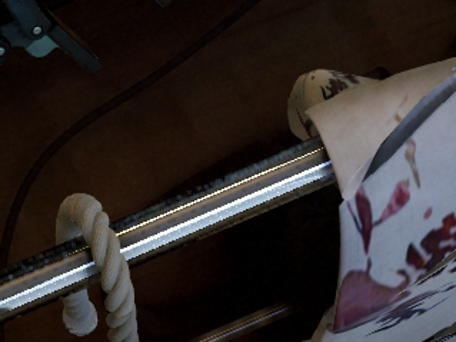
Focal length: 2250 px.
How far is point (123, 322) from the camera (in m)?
0.944
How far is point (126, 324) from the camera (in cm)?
94.4
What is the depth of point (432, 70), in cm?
97.4
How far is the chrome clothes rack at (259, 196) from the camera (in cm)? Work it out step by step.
Actual span ~ 2.1 cm
Edge pixels: (213, 179), (233, 224)
Span in pixels = sqrt((233 - 213)**2 + (224 - 179)**2) = 49 px
Distance = focal length * actual span / span in pixels = 2250 * 2.1 / 49 = 96.4 cm
